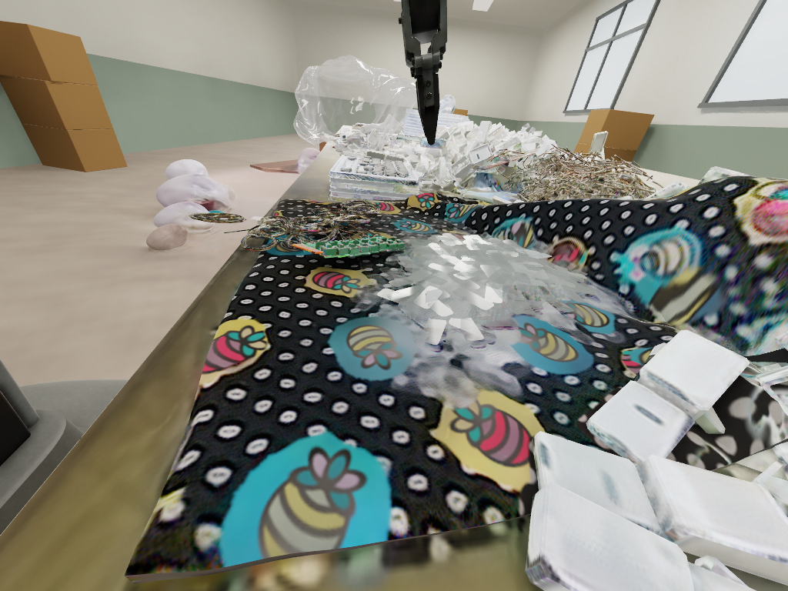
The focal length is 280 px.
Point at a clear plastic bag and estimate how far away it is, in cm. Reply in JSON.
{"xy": [345, 90], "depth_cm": 71.7}
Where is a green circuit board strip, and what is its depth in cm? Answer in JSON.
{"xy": [335, 248], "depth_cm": 14.9}
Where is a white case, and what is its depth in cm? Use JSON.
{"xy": [703, 375], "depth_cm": 9.0}
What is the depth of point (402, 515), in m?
0.066
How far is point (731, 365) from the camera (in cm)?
9.1
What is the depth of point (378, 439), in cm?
8.0
